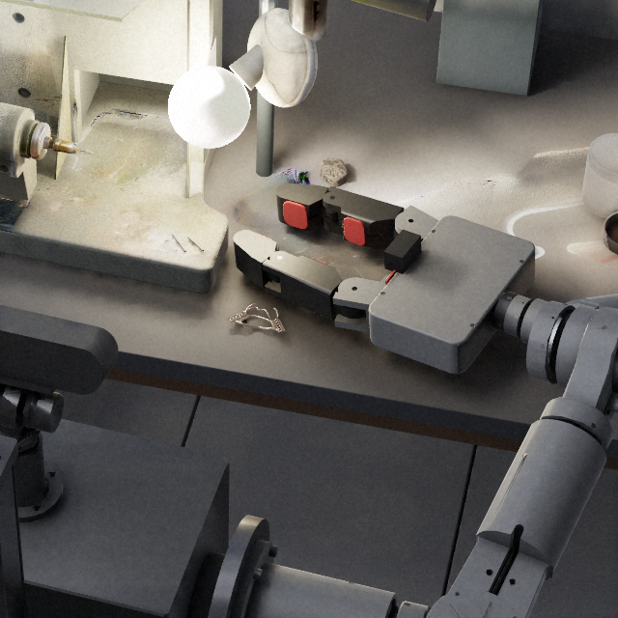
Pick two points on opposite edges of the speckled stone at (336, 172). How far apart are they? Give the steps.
True span ≈ 3.2 cm
Opposite edges: (319, 172), (347, 172)
Span in the image = 347 - 319 = 28 px
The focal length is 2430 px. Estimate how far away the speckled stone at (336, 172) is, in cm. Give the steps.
Depth = focal length * true span / span in the image = 2430 * 3.2 / 28 = 277.7 cm
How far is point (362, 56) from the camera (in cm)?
290.7
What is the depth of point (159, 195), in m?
2.667
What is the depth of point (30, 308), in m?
2.602
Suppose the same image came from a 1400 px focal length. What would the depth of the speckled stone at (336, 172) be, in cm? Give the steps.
Depth = focal length * true span / span in the image = 1400 * 3.2 / 28 = 160.0 cm
